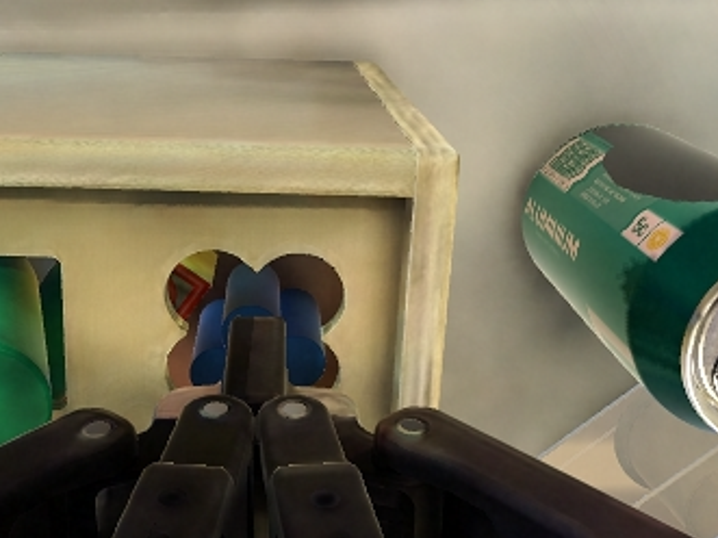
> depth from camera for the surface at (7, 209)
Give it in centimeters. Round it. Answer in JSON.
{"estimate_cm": 18}
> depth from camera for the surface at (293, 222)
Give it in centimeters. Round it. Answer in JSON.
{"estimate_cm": 18}
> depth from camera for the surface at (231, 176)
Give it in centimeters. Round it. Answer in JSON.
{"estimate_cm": 17}
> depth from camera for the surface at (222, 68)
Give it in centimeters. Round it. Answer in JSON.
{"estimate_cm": 27}
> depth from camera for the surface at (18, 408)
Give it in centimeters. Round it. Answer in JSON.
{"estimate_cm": 16}
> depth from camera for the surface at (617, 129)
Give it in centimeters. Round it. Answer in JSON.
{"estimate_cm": 30}
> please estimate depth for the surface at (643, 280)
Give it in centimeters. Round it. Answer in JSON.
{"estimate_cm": 22}
